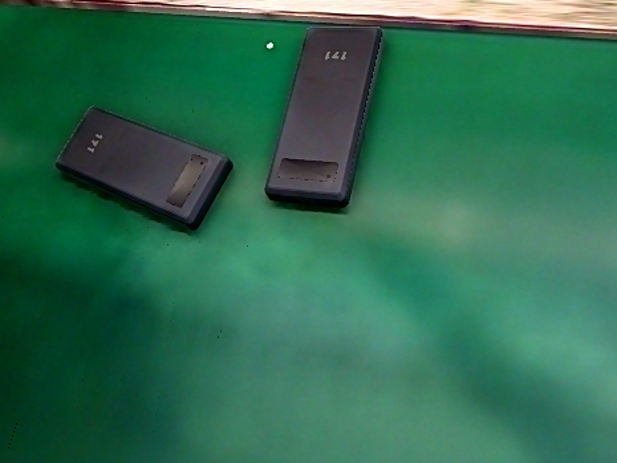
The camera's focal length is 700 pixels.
[request] In three-dimensional space, how far apart are the point at (587, 292) and the point at (194, 273)? (Unit: mm) Leave out the unit.
[reply] 205
[request] Checking: how far is the point at (194, 273) from my camera right now? (Unit: mm) Leave out the unit.
[reply] 395
[request] depth check: the point at (441, 458) vs the point at (305, 113), which is farther
[reply] point at (305, 113)
[request] I'd like to know which is nearer the camera: the point at (437, 8) or the point at (512, 309).
[reply] point at (512, 309)
[request] Camera-to-point at (167, 403) range? (Unit: mm) Leave out the unit.
[reply] 370
[request] Find the distance between the point at (587, 292) and the camera. (Unit: mm) Leave out the unit.
[reply] 337
[request] Estimate the real-world distance between the point at (167, 403) and the point at (441, 458). (Unit: mm) Leave out the unit.
[reply] 145
